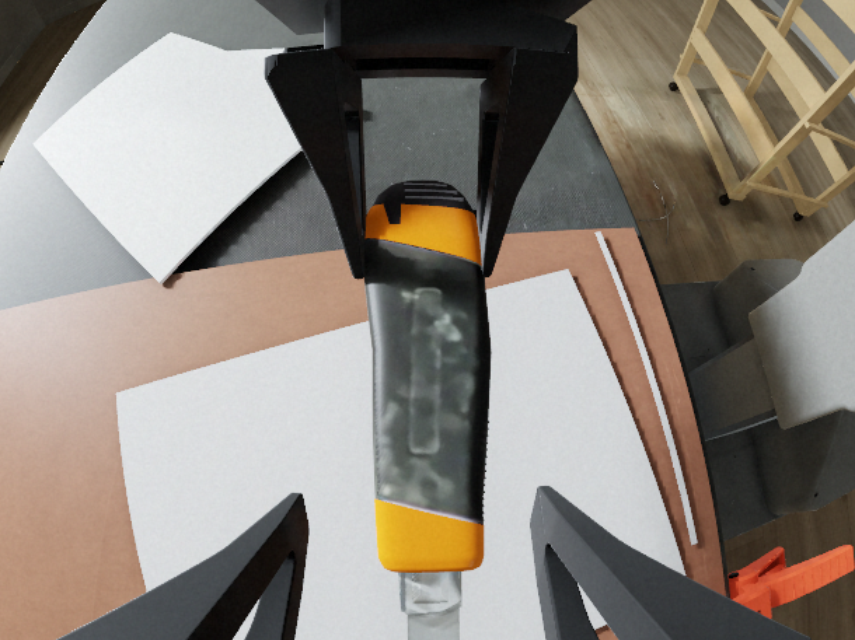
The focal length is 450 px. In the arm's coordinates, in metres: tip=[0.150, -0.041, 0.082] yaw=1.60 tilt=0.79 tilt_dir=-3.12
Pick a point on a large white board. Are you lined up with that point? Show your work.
Large white board: at (153, 112)
Going straight down, the gripper lands at: (419, 509)
Offset right in the image ≈ -0.244 m
Offset up in the image ≈ 0.306 m
Image right, in the arm's axes = (cos(yaw), sin(yaw)) = (cos(1.60), sin(1.60)) = (-0.029, 1.000)
Image up, in the arm's axes = (-sin(yaw), cos(yaw)) = (-1.000, -0.029)
Move = offset right × image right + offset up × image up = -0.244 × (-0.029, 1.000) + 0.306 × (-1.000, -0.029) = (-0.299, -0.253) m
Target = tip + move = (0.150, -0.041) + (-0.299, -0.253) = (-0.149, -0.294) m
Length of the move = √((-0.299)² + (-0.253)²) = 0.392 m
Lined up (within 0.02 m)? 0.392 ≥ 0.02, so no
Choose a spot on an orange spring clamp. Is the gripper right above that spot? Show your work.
Orange spring clamp: at (760, 580)
Going straight down, the gripper lands at: (419, 509)
Offset right in the image ≈ 0.213 m
Offset up in the image ≈ -0.068 m
Image right, in the arm's axes = (cos(yaw), sin(yaw)) = (cos(1.60), sin(1.60)) = (-0.029, 1.000)
Image up, in the arm's axes = (-sin(yaw), cos(yaw)) = (-1.000, -0.029)
Move = offset right × image right + offset up × image up = 0.213 × (-0.029, 1.000) + (-0.068) × (-1.000, -0.029) = (0.062, 0.215) m
Target = tip + move = (0.150, -0.041) + (0.062, 0.215) = (0.212, 0.174) m
Length of the move = √(0.062² + 0.215²) = 0.224 m
Lined up (within 0.02 m)? 0.224 ≥ 0.02, so no
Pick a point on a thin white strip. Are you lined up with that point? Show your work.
Thin white strip: at (628, 311)
Going straight down, the gripper lands at: (419, 509)
Offset right in the image ≈ 0.128 m
Offset up in the image ≈ 0.110 m
Image right, in the arm's axes = (cos(yaw), sin(yaw)) = (cos(1.60), sin(1.60)) = (-0.029, 1.000)
Image up, in the arm's axes = (-sin(yaw), cos(yaw)) = (-1.000, -0.029)
Move = offset right × image right + offset up × image up = 0.128 × (-0.029, 1.000) + 0.110 × (-1.000, -0.029) = (-0.114, 0.125) m
Target = tip + move = (0.150, -0.041) + (-0.114, 0.125) = (0.036, 0.084) m
Length of the move = √((-0.114)² + 0.125²) = 0.169 m
Lined up (within 0.02 m)? 0.169 ≥ 0.02, so no
